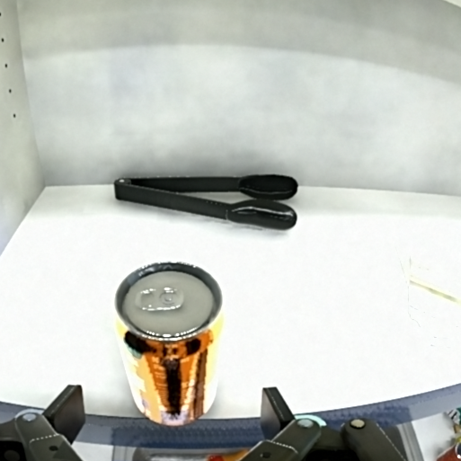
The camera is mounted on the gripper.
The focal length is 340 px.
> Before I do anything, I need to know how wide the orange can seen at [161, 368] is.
5cm
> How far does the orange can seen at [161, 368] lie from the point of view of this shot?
16cm
